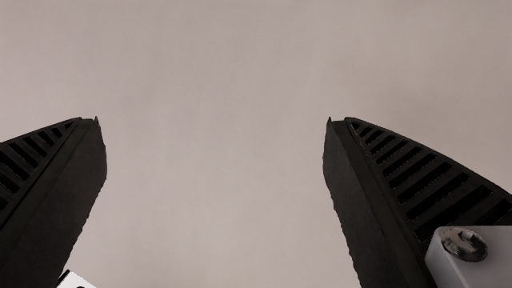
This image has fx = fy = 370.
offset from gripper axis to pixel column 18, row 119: left by 13.3 cm / down by 4.5 cm
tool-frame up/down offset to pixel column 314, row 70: down by 1.1 cm
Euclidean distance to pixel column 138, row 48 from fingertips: 12.3 cm
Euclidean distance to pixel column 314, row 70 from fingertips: 11.4 cm
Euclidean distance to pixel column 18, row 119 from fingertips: 18.0 cm
